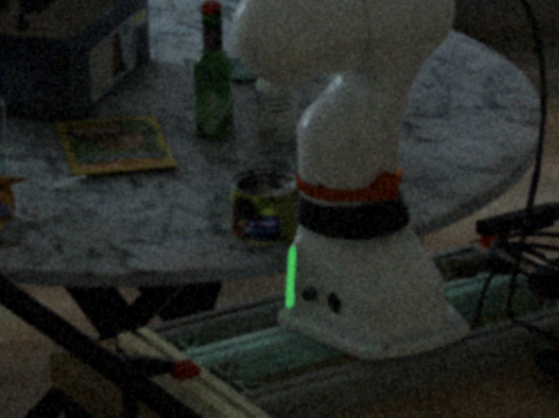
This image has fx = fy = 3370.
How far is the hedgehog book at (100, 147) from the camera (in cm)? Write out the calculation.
True span ≈ 13.2 cm
Edge pixels: (63, 151), (167, 142)
Apparent span = √((167 − 63)² + (151 − 142)²) = 104 px
Distance = focal length × true span / apparent span = 3370 × 13.2 / 104 = 427.7 cm
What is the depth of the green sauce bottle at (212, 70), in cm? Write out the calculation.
True span ≈ 16.3 cm
Edge pixels: (211, 14), (214, 139)
Apparent span = √((214 − 211)² + (139 − 14)²) = 125 px
Distance = focal length × true span / apparent span = 3370 × 16.3 / 125 = 439.4 cm
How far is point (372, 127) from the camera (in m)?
3.631
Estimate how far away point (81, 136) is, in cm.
429.4
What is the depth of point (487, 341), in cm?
366.1
